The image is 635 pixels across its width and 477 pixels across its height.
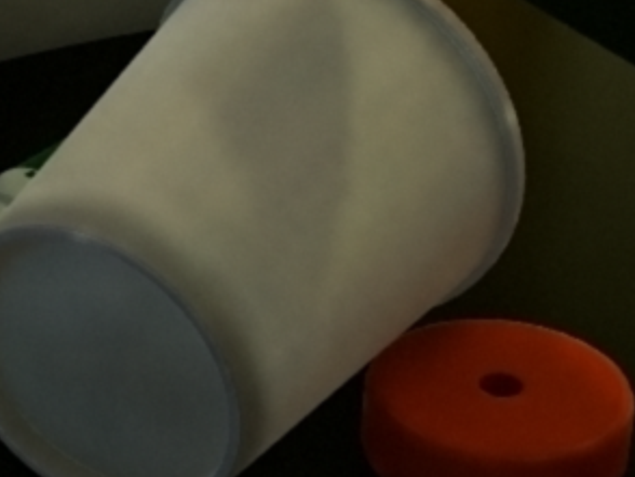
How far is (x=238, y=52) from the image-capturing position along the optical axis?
0.340 m

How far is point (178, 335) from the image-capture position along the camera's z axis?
0.320 metres

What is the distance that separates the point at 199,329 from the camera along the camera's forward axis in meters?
0.312

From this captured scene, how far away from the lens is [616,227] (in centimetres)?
41.7

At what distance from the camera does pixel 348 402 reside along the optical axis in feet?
1.197

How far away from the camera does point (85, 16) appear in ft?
1.473

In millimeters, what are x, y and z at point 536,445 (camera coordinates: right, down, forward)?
(28, 27, 337)

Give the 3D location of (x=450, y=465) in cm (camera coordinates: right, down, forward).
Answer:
(1.7, 2.9, 33.6)

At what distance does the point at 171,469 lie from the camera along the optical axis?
1.092 ft

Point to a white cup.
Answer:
(236, 169)

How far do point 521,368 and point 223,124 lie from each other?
5.6 centimetres

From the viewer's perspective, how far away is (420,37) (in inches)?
13.77

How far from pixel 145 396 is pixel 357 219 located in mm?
35
